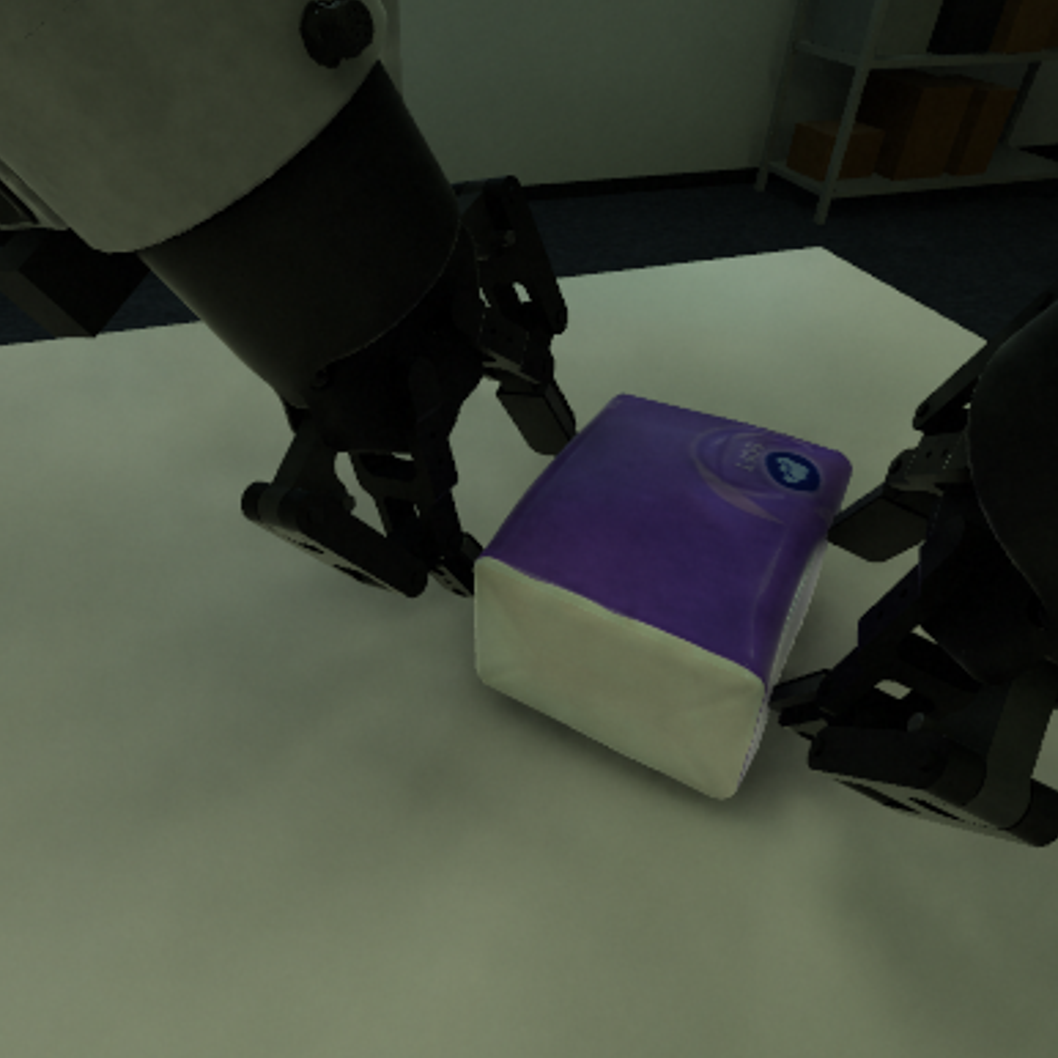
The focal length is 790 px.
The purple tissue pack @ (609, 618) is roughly 111 mm across.
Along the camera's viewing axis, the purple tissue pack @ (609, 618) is 229 mm out.
